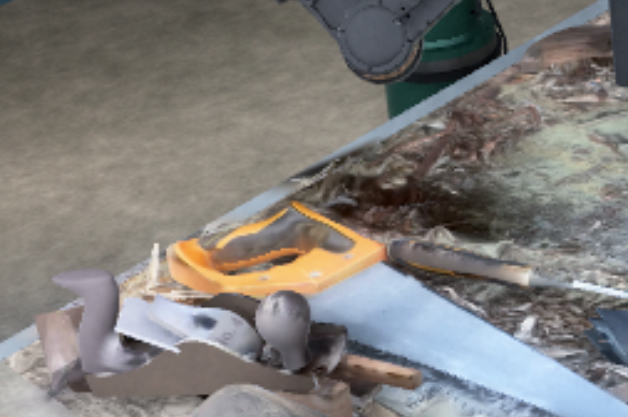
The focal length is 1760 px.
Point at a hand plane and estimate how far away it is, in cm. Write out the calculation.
Pixel: (271, 348)
Endpoints: (76, 332), (347, 332)
Size in pixels = 347 - 76 = 271 px
Physical size ≈ 22.0 cm
Distance from the camera = focal length * physical size / size in pixels = 1760 * 22.0 / 271 = 142.9 cm
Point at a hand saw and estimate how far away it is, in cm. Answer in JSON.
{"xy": [356, 281], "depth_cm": 150.8}
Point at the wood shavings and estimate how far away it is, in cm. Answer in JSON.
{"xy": [445, 155], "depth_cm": 171.8}
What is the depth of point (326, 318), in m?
1.469
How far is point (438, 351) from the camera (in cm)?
140.7
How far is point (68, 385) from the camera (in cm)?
145.1
